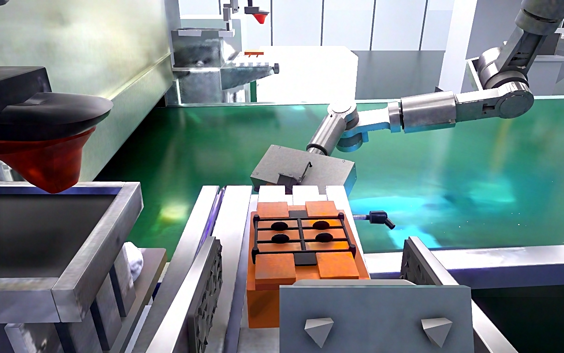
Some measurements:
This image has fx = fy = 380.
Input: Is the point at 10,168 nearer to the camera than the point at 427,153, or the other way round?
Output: the point at 10,168
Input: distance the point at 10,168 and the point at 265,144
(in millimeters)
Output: approx. 717 millimetres
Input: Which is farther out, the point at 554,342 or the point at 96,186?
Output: the point at 554,342
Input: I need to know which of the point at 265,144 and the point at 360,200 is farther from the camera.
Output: the point at 265,144
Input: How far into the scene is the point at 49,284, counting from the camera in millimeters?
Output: approx. 187 millimetres
